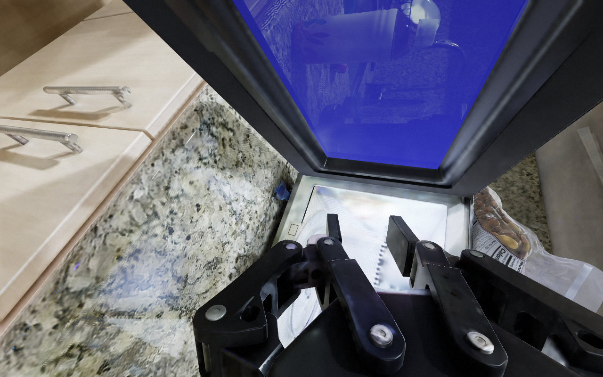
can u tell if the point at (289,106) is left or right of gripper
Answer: left
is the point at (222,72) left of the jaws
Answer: yes
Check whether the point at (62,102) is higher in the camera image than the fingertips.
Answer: yes
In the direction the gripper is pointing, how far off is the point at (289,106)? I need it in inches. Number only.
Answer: 3.8
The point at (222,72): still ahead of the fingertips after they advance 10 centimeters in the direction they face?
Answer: no
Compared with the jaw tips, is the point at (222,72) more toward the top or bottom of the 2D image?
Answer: top
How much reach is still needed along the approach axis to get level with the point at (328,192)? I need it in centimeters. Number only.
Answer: 26.5
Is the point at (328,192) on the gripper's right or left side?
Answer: left
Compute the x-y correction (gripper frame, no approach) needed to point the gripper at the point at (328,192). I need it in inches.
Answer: left by 0.5, down by 2.4
